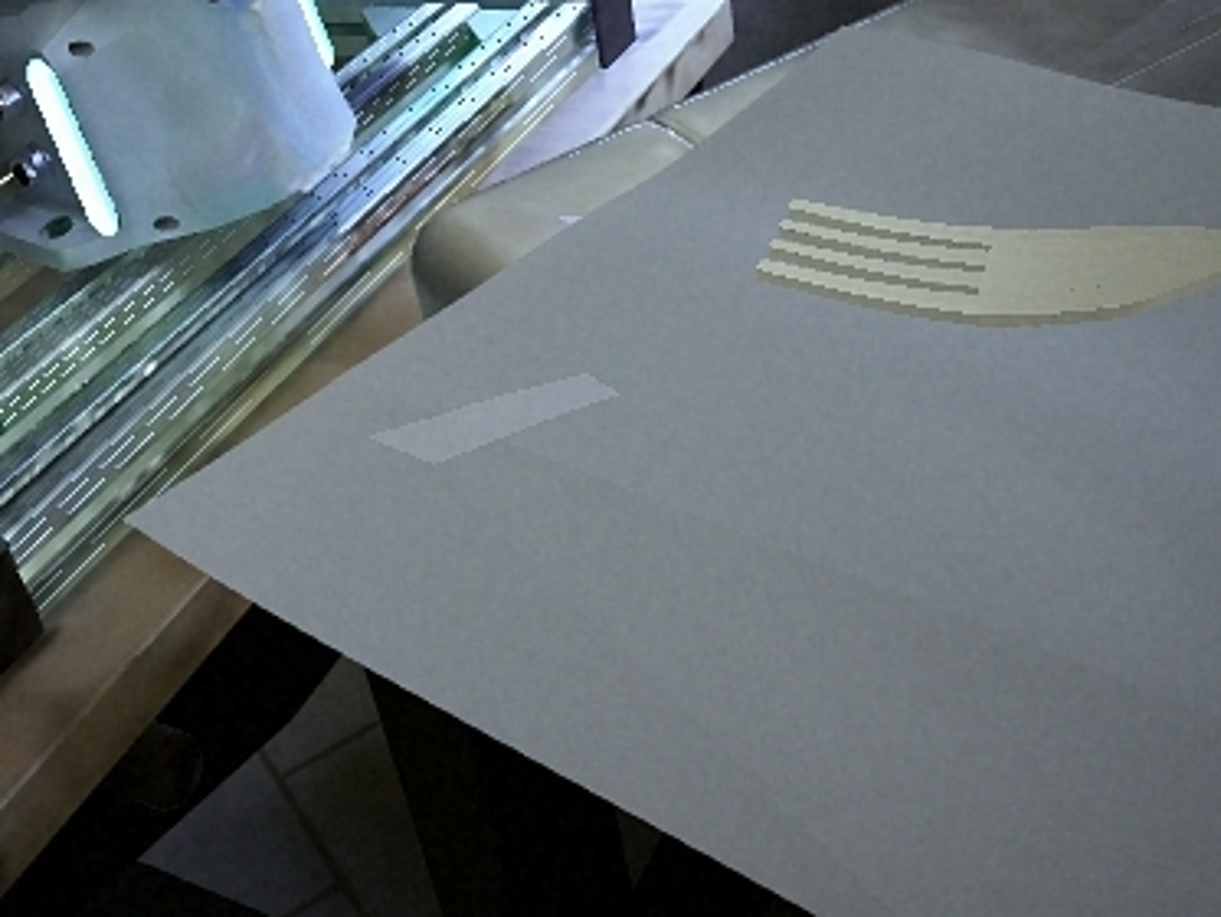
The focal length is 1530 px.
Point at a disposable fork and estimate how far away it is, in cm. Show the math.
Position in the image: (950, 286)
Edge pixels: (770, 255), (1213, 284)
Size in the image = √((1213 - 770)² + (284 - 255)²) = 444 px
Actual size ≈ 5.7 cm
Distance from the camera = focal length · actual size / size in the image = 1530 · 5.7 / 444 = 19.6 cm
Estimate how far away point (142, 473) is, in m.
0.56
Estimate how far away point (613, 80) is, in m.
0.80
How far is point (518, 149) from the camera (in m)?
0.75
